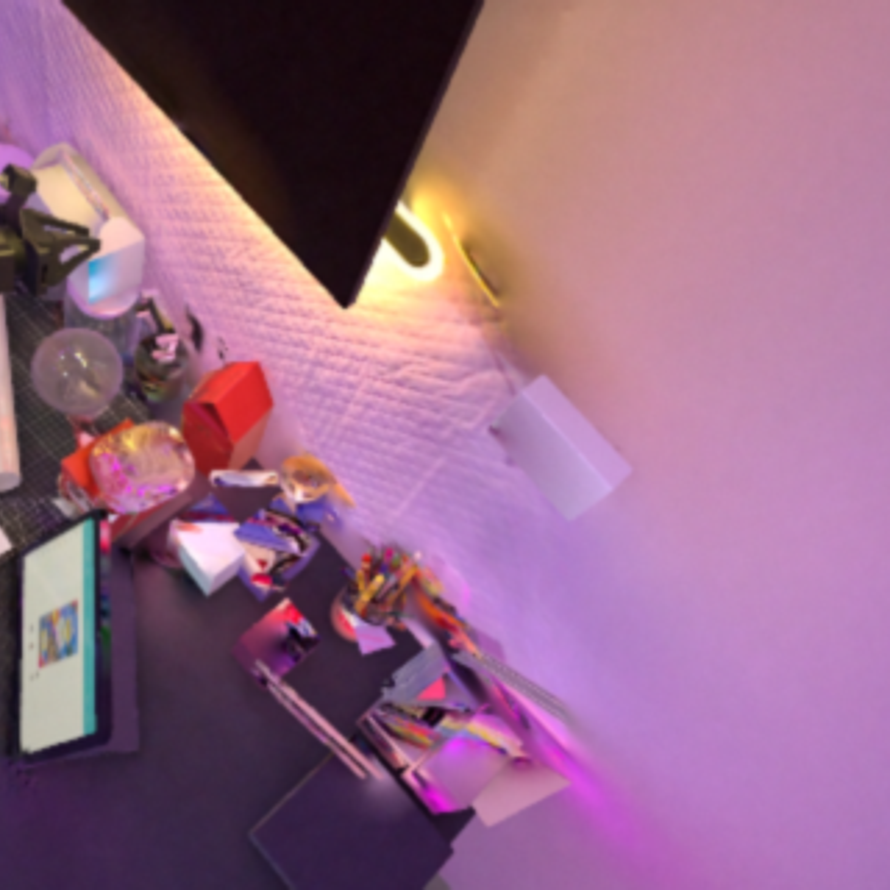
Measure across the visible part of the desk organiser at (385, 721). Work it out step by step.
Physical size ~ 15.6 cm
Opposite edges: (395, 692), (486, 784)
Size in the image = sqrt((486 - 395)**2 + (784 - 692)**2) = 129 px
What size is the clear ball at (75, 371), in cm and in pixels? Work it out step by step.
Physical size ~ 11.3 cm
Opposite edges: (31, 371), (121, 371)
Size in the image = 121 - 31 = 90 px
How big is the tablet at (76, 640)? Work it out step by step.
Physical size ~ 27.2 cm
Opposite edges: (76, 518), (76, 759)
Size in the image = 759 - 518 = 241 px
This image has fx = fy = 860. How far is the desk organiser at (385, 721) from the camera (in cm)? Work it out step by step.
Distance = focal length * physical size / size in the image = 860 * 15.6 / 129 = 104.0 cm
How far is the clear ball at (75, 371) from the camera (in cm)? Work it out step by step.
Distance = focal length * physical size / size in the image = 860 * 11.3 / 90 = 108.0 cm
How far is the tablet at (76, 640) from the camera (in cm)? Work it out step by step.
Distance = focal length * physical size / size in the image = 860 * 27.2 / 241 = 97.1 cm
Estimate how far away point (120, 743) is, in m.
1.04
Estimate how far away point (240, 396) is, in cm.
108.7
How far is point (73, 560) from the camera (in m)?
1.01
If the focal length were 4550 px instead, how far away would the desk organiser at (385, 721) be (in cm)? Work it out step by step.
Distance = focal length * physical size / size in the image = 4550 * 15.6 / 129 = 550.2 cm
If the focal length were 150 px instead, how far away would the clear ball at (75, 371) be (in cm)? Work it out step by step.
Distance = focal length * physical size / size in the image = 150 * 11.3 / 90 = 18.8 cm
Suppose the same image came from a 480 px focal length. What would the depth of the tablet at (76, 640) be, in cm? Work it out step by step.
Distance = focal length * physical size / size in the image = 480 * 27.2 / 241 = 54.2 cm
